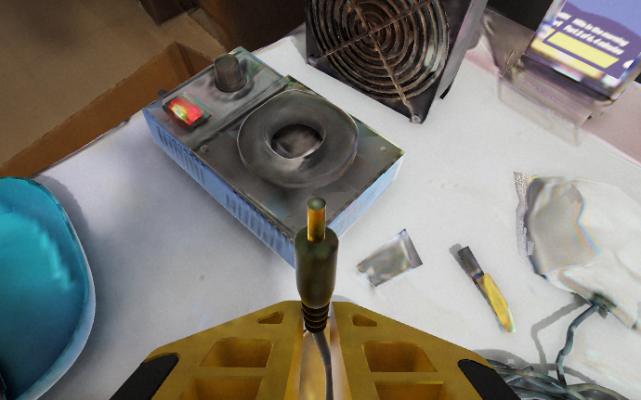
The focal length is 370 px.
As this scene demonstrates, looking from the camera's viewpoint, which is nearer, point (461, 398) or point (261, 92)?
point (461, 398)

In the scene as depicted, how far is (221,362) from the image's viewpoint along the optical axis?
0.241 feet

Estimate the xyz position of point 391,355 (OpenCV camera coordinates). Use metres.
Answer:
(0.014, 0.031, 0.074)

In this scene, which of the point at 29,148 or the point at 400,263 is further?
the point at 29,148

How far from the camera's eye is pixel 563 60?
0.284m

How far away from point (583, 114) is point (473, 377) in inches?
12.05

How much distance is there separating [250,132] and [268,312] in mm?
152

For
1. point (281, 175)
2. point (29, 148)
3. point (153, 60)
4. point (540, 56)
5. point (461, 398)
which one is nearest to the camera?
point (461, 398)

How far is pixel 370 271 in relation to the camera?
234mm

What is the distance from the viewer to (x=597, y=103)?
0.926ft

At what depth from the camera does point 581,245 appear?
0.214 metres

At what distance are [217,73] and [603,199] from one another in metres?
0.251

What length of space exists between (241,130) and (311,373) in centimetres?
14.0

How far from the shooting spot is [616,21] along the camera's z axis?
0.248 m

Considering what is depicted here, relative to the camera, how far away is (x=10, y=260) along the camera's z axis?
235 mm

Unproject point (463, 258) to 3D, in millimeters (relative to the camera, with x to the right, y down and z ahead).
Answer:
(89, 37, 234)

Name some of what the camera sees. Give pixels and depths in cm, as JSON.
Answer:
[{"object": "blue solder pot", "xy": [254, 145], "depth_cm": 21.2}, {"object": "crumpled whitish sheet", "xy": [555, 223], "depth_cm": 23.3}, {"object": "barrel plug cable", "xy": [316, 255], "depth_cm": 6.9}, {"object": "cooling fan", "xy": [415, 40], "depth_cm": 24.3}, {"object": "small silvery rectangle", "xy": [383, 267], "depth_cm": 23.5}, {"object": "blue tray", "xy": [5, 258], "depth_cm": 23.5}]

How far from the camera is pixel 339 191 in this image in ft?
0.700
